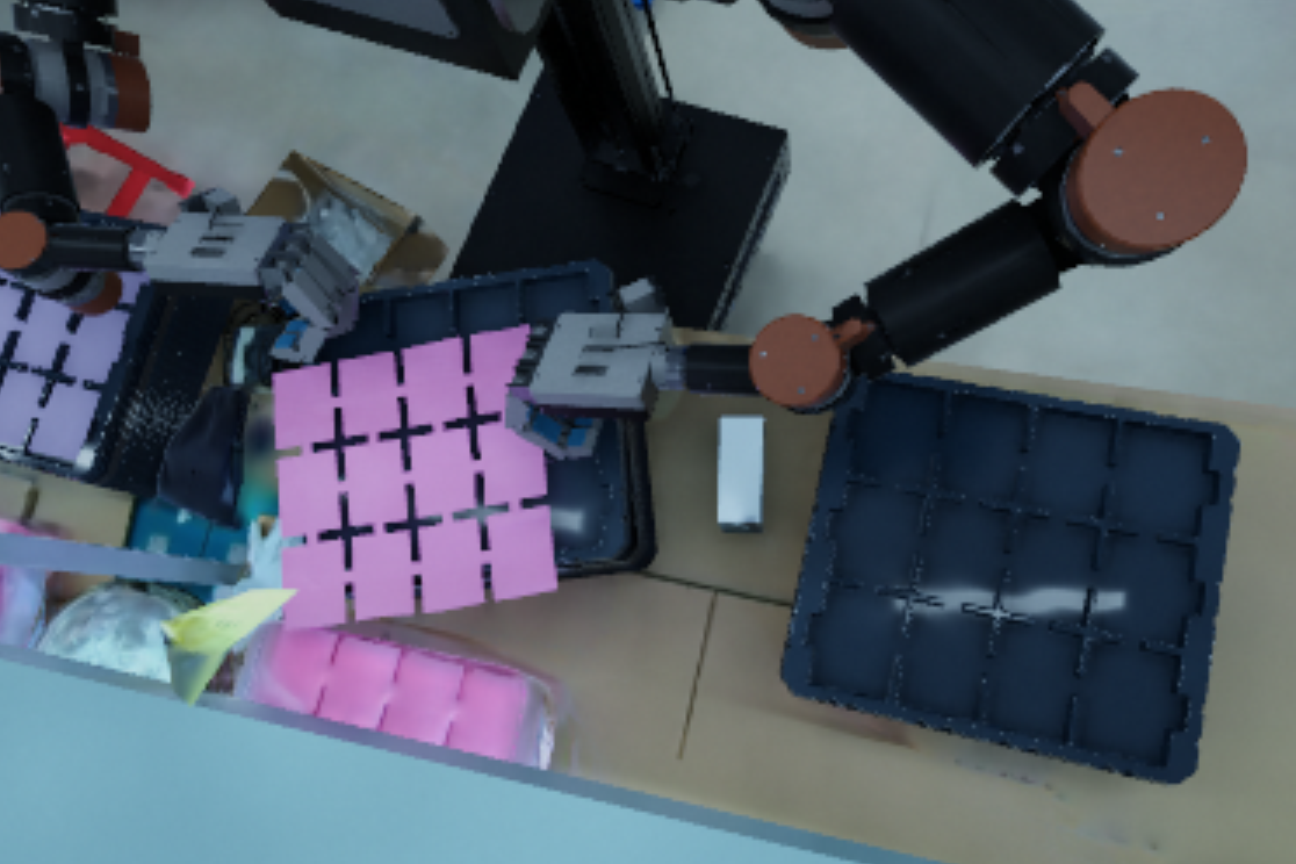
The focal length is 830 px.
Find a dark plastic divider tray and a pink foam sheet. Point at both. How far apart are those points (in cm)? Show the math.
Dark plastic divider tray: at (461, 297), depth ~ 99.0 cm
Pink foam sheet: at (527, 559), depth ~ 91.3 cm
Gap across the image ~ 31.8 cm
Depth gap = 99.0 - 91.3 = 7.7 cm
Total distance = sqrt(gap across the image**2 + depth gap**2) = sqrt(31.8**2 + 7.7**2) = 32.7 cm
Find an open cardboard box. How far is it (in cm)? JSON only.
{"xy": [290, 186], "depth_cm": 156.0}
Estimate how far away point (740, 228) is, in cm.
152.2
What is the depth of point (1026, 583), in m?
0.81
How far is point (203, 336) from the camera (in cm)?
115.9
